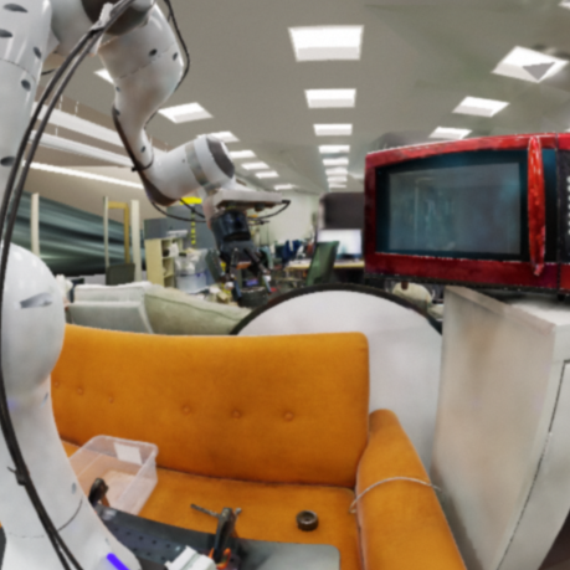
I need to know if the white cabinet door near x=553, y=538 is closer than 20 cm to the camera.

no

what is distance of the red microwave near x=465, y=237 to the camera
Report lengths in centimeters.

approx. 49.1 cm

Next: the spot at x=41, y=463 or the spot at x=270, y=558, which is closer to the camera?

the spot at x=41, y=463

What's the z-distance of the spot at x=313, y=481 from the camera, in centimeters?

approx. 89.9 cm

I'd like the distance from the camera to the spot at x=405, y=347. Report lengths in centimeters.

approx. 110.7 cm

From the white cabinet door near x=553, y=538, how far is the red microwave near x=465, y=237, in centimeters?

approx. 65.0 cm

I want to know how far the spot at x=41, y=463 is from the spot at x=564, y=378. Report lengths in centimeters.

approx. 60.4 cm

